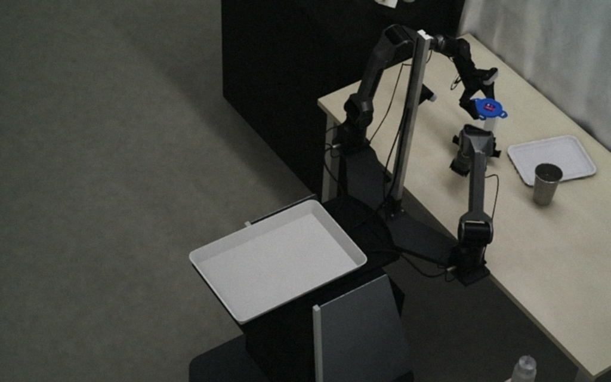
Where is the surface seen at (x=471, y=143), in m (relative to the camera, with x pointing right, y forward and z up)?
(0.489, 3.563, 0.140)

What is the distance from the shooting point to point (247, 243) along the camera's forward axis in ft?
12.036

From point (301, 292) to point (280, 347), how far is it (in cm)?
41.1

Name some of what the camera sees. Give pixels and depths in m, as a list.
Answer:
- silver metal cup (552, 172): 3.843 m
- squeeze bottle (525, 369): 3.328 m
- blue lid (483, 107): 3.930 m

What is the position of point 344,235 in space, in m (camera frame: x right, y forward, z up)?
(0.119, 3.672, -0.135)

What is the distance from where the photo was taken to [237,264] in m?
3.609

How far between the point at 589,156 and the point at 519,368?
99.0cm

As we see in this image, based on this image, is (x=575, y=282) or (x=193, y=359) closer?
(x=575, y=282)

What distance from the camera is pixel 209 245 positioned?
3.604 m

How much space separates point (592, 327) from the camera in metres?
3.537

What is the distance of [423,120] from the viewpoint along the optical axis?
4.131 m

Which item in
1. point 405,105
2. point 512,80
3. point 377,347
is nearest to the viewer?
point 405,105

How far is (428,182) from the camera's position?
3924 millimetres

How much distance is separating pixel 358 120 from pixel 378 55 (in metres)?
0.235

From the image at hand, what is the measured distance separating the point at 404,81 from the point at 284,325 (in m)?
1.026

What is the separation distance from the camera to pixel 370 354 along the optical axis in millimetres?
3909

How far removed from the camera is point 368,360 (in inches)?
154.72

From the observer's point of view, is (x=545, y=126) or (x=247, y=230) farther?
(x=545, y=126)
